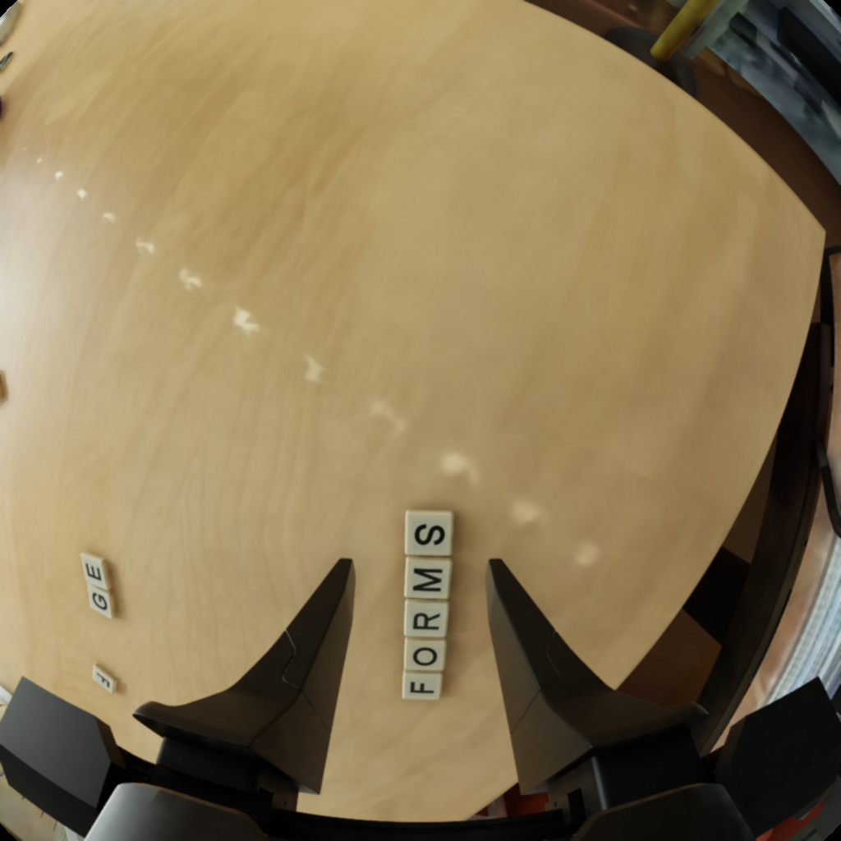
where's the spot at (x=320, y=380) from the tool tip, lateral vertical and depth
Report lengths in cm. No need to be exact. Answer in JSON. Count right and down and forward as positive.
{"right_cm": -4, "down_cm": -4, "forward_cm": 5}
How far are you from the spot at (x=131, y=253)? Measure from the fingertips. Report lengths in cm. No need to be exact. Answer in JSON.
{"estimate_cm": 18}
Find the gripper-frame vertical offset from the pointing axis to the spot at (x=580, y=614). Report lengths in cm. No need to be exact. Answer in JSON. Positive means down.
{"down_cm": 6}
